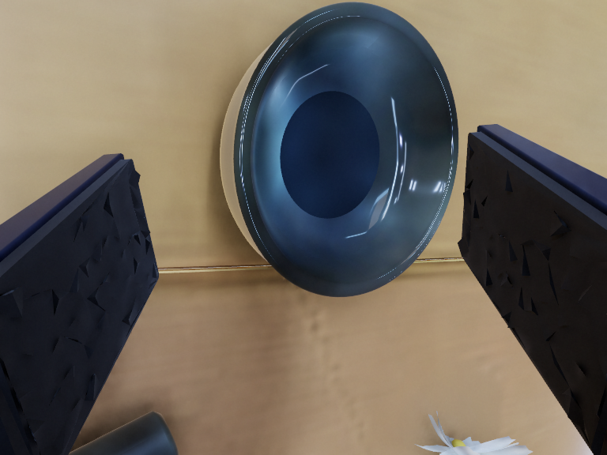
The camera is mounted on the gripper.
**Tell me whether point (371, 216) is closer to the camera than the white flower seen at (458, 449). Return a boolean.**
true

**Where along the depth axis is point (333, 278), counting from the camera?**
0.159m

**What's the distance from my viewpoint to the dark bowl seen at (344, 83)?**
0.169m

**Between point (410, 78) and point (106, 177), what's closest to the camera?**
point (106, 177)

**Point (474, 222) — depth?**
0.088m

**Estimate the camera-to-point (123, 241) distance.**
0.081m

